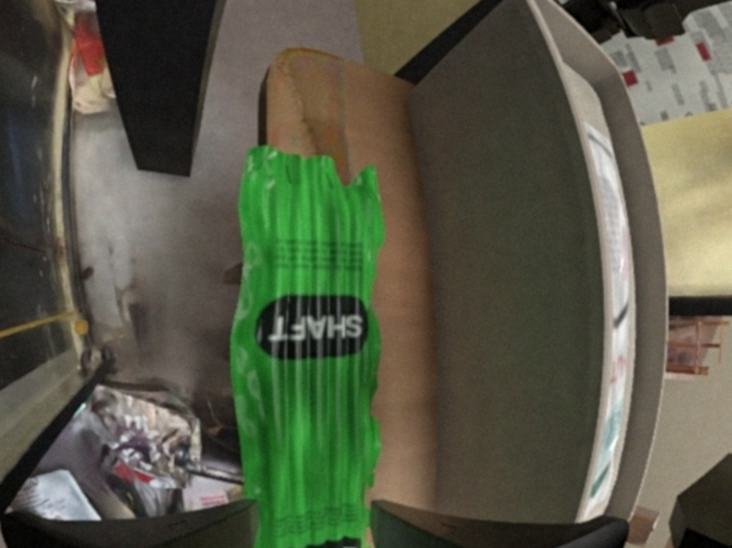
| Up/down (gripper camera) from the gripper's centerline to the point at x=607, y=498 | down |
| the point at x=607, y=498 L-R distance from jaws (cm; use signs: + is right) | 17.3 |
